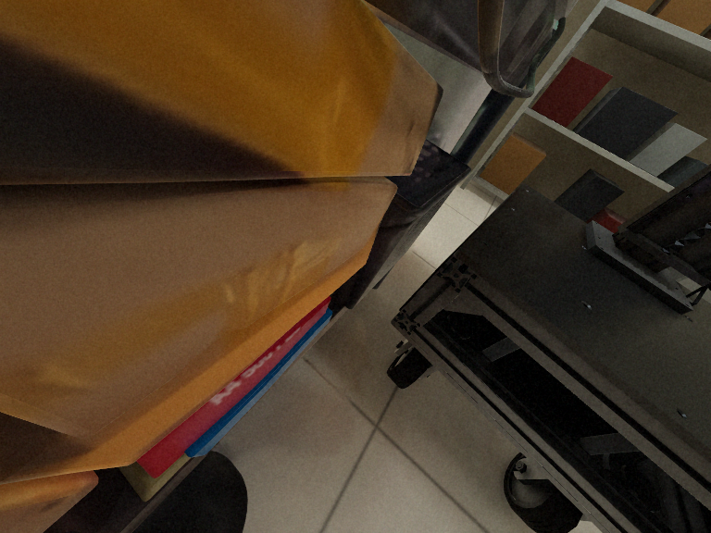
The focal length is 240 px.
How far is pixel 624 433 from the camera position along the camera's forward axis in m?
0.248

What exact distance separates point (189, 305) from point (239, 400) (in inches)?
6.94

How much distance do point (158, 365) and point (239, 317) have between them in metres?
0.032

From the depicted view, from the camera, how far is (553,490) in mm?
416

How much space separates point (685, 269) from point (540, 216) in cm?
22.7

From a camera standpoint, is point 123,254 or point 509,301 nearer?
point 123,254

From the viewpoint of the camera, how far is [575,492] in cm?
31.3

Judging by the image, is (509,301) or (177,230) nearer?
(177,230)

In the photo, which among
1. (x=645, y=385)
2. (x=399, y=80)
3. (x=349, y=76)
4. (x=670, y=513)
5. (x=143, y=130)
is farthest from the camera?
(x=670, y=513)

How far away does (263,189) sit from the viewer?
0.215 feet

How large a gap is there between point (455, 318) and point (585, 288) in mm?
185

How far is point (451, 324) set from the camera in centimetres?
42.3

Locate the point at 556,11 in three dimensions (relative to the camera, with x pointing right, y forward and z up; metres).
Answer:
(0.202, 0.237, 0.256)

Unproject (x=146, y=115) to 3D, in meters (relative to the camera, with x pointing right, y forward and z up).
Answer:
(-0.029, 0.033, 0.021)

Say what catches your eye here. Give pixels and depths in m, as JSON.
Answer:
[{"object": "blue paper ream", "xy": [198, 448], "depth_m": 0.184}]

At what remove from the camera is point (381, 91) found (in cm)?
7.8

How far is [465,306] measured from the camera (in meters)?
0.310

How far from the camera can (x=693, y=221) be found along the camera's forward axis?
40.1 cm
